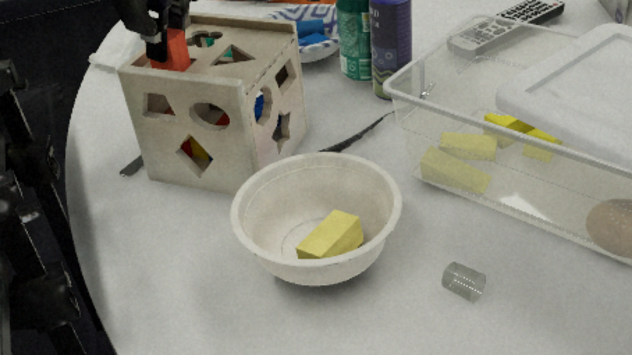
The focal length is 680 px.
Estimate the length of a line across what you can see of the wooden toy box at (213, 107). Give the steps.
Physical size ≈ 20.9 cm
Opposite edges: (202, 12), (224, 193)
Apparent size = √((224 - 202)² + (193 - 12)²) = 182 px
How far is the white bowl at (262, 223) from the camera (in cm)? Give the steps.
Physical size ≈ 14.4 cm
Opposite edges: (264, 267), (370, 161)
Apparent size = √((370 - 264)² + (267 - 161)²) = 150 px
Distance = focal length × physical size / apparent size = 680 × 14.4 / 150 = 65.3 cm
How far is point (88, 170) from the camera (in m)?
0.782
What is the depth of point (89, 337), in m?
1.528
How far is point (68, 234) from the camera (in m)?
0.720
